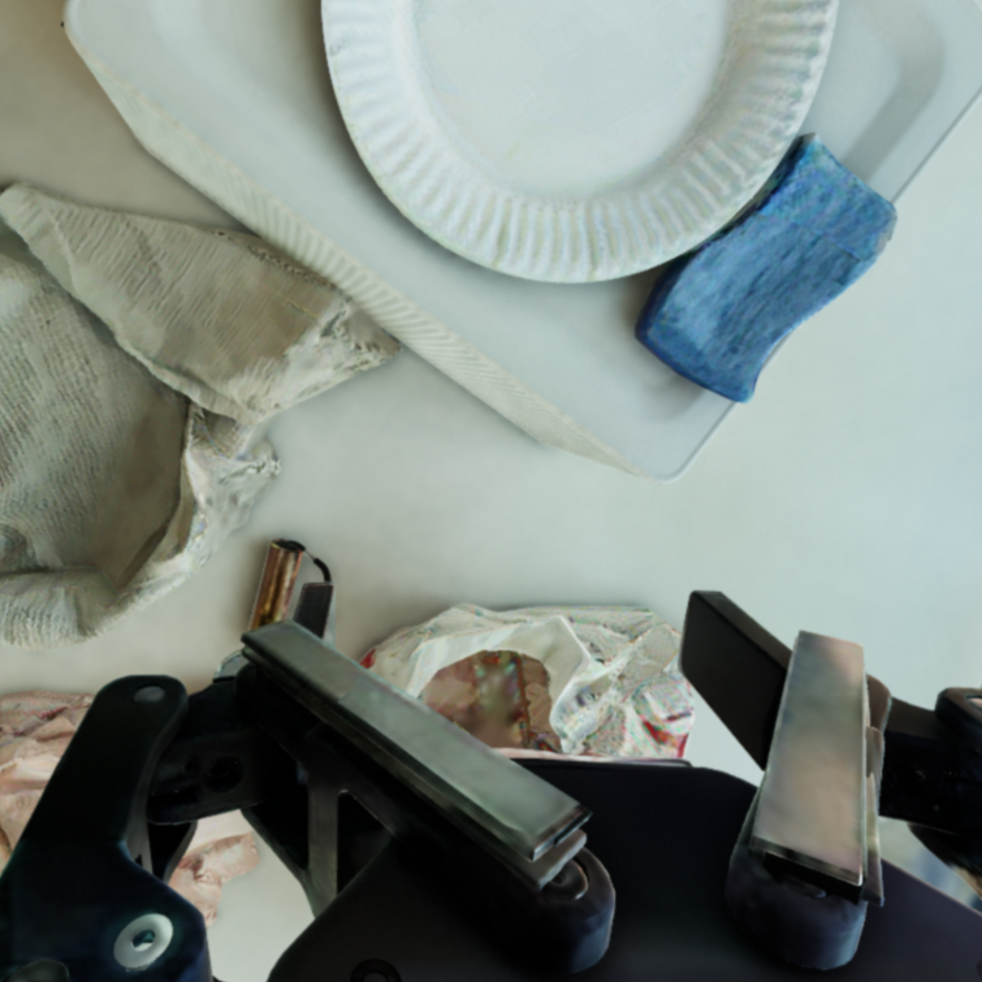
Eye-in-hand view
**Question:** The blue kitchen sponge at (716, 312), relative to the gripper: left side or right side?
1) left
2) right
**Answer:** 2

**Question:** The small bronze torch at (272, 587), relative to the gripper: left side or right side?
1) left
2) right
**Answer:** 1

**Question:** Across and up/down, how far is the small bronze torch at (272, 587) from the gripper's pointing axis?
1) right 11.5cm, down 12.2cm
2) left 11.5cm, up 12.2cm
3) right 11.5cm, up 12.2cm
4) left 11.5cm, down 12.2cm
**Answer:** 4

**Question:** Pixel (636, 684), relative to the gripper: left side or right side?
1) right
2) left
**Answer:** 1

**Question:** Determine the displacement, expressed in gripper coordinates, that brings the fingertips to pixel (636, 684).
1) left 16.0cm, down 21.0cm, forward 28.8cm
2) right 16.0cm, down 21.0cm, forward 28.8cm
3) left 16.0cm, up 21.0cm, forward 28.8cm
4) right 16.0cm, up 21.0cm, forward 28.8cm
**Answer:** 2

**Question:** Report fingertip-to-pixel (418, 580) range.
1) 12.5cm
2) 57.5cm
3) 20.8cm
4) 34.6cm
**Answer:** 4

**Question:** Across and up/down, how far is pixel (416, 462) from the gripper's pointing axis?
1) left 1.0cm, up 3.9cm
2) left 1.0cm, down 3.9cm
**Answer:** 2

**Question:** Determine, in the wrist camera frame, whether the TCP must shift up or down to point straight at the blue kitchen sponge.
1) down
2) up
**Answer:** 2

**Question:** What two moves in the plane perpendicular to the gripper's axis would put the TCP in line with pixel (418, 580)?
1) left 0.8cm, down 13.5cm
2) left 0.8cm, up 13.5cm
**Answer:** 1

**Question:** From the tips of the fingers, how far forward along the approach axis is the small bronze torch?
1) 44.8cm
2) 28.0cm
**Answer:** 2

